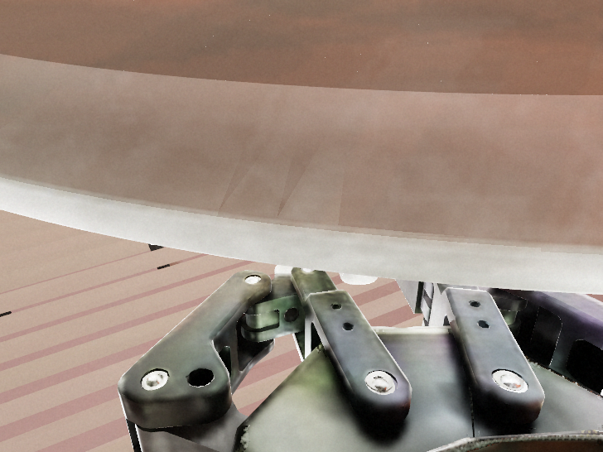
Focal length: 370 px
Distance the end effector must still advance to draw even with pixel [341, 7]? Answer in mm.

about 19 mm

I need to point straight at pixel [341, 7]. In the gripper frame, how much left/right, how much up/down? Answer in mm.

10 mm to the left, 99 mm up

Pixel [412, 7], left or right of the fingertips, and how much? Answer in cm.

1.8 cm to the right

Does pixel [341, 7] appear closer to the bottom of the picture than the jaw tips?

no

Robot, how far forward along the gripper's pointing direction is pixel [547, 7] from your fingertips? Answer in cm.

about 1.2 cm

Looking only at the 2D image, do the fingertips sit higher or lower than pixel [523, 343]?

higher

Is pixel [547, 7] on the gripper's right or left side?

right

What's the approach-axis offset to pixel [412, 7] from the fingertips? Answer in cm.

about 1.5 cm

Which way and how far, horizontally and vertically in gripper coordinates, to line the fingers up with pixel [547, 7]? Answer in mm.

70 mm to the right, 98 mm up

